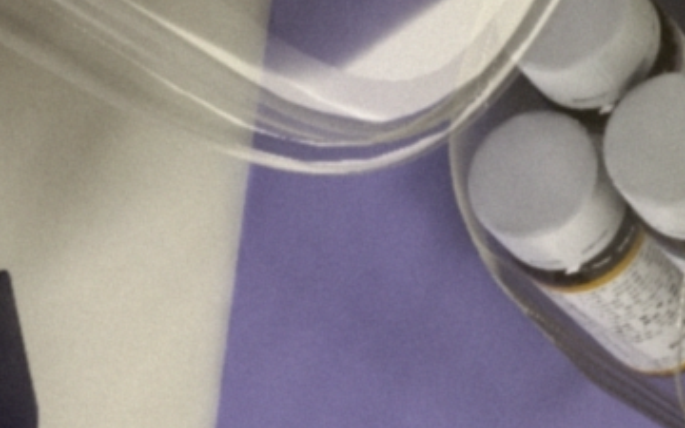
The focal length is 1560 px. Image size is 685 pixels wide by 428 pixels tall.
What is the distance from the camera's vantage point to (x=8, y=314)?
156mm

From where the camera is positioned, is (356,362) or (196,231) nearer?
(196,231)

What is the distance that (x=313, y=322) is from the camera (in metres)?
0.225

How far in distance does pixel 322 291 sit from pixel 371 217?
0.013 metres

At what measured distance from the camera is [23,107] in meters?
0.169

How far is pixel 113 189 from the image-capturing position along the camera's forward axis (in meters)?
0.185

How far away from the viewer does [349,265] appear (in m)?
0.228

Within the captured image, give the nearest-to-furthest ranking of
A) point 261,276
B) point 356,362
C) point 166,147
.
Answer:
1. point 166,147
2. point 261,276
3. point 356,362

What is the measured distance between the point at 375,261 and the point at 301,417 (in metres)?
0.025

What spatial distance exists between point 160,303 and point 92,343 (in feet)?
0.038

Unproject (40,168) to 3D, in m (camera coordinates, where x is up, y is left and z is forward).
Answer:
(0.005, 0.033, 0.174)

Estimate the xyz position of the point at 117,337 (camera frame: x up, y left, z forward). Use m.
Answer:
(-0.015, 0.027, 0.195)

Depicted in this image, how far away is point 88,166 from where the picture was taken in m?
0.180

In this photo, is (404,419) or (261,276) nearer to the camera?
(261,276)

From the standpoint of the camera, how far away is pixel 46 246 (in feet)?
0.588

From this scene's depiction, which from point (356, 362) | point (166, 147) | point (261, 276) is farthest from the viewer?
point (356, 362)

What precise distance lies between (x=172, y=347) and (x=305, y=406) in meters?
0.034

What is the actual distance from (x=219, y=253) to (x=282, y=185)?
1.2cm

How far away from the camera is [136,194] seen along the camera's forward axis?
18.8cm

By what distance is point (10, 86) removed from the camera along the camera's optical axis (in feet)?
0.546

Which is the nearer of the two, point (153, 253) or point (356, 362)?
point (153, 253)

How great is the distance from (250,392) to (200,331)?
1.5 cm

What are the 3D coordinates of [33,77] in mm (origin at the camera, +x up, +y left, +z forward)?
(15, 33, 169)
